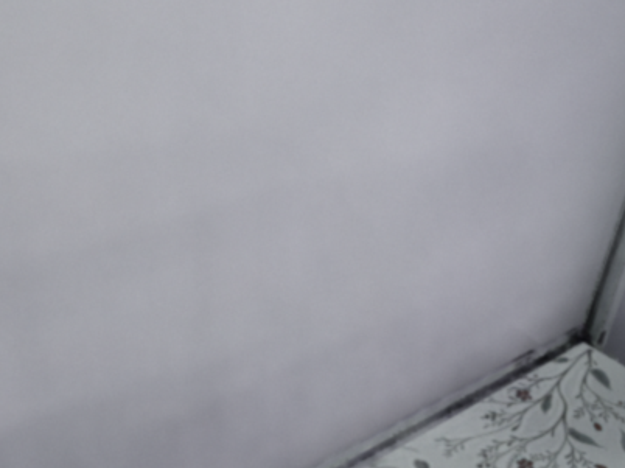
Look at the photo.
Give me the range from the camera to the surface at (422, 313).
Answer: About 581mm.
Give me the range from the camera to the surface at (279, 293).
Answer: About 465mm.
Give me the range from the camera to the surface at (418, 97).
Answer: About 464mm.
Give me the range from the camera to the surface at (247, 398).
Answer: About 491mm.
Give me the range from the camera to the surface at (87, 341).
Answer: About 386mm.
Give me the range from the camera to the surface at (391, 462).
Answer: About 577mm.
